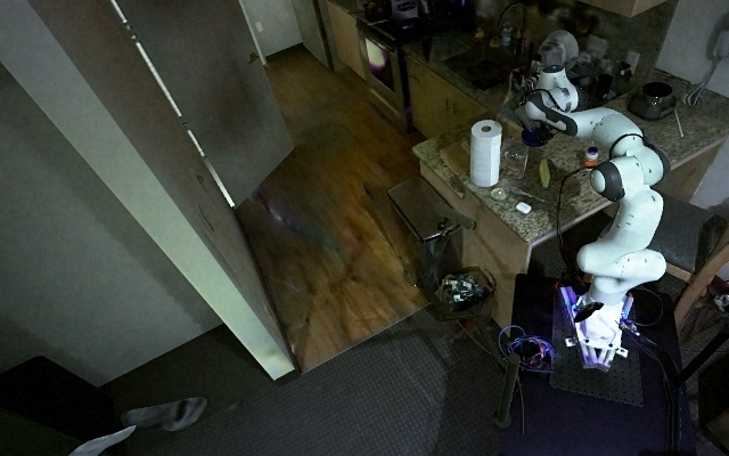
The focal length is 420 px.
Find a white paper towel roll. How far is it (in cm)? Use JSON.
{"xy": [481, 144], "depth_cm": 180.0}
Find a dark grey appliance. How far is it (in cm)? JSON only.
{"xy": [650, 108], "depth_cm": 203.0}
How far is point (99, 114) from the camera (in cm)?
117.2
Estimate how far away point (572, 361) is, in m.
1.60
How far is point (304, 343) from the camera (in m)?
2.69
